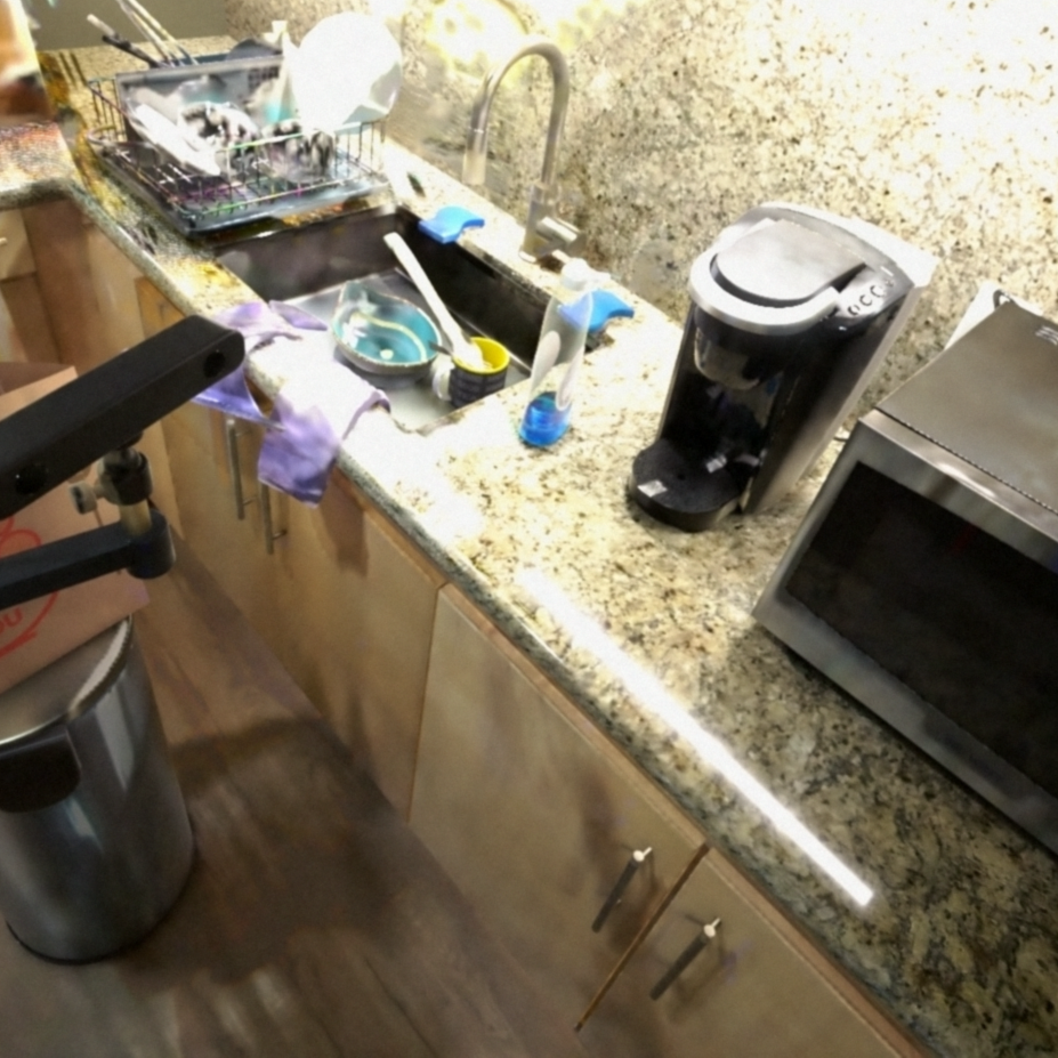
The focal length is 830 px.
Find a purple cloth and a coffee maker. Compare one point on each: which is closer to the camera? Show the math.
Purple cloth: at (259, 321), depth ≈ 112.5 cm
Coffee maker: at (743, 330), depth ≈ 79.6 cm
Comparison: 79.6 < 112.5
Closer to the camera: coffee maker
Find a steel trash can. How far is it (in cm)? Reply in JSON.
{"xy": [61, 797], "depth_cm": 95.9}
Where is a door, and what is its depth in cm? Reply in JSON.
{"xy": [519, 815], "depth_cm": 108.1}
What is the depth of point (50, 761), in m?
0.91
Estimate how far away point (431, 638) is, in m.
1.07
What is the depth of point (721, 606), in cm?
88.9
